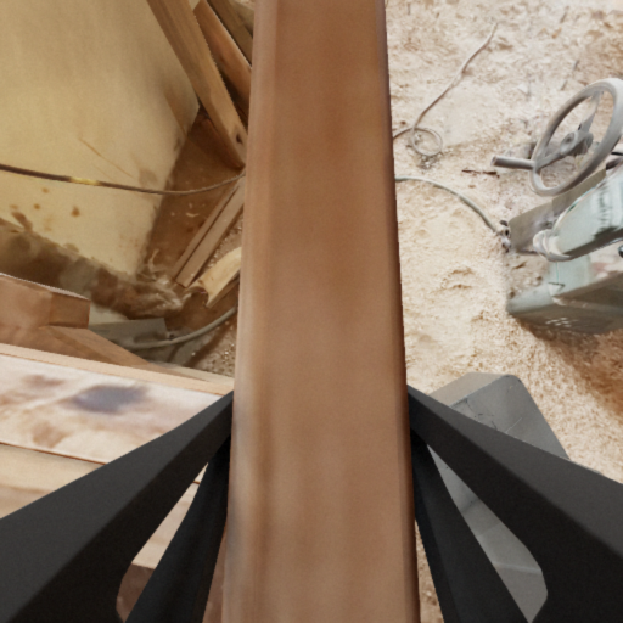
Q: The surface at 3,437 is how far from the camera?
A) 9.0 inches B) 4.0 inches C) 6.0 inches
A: C)
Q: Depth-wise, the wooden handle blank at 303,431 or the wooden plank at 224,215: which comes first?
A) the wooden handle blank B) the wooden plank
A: A)
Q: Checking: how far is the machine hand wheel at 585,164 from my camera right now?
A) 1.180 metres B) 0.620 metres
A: B)
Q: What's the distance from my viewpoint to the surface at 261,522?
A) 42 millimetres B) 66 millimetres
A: B)
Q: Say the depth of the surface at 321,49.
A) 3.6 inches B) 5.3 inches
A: A)
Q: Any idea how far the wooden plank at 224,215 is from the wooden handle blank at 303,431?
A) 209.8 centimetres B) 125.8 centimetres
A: B)
